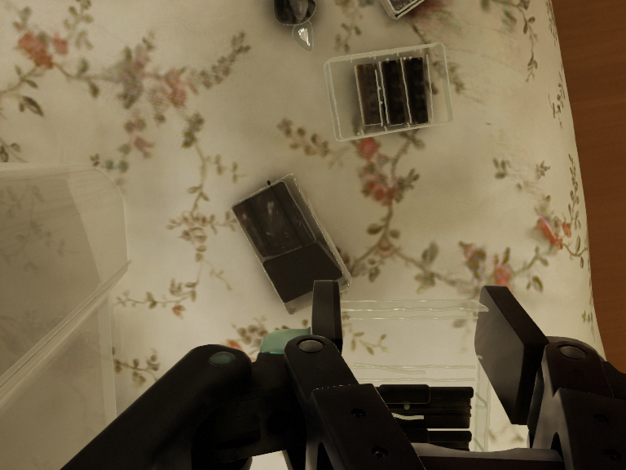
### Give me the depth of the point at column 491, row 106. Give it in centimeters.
33.8cm.

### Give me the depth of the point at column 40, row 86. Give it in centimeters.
34.3cm.

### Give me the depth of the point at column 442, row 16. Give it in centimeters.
32.6cm.

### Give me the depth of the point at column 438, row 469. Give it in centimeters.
9.1cm.

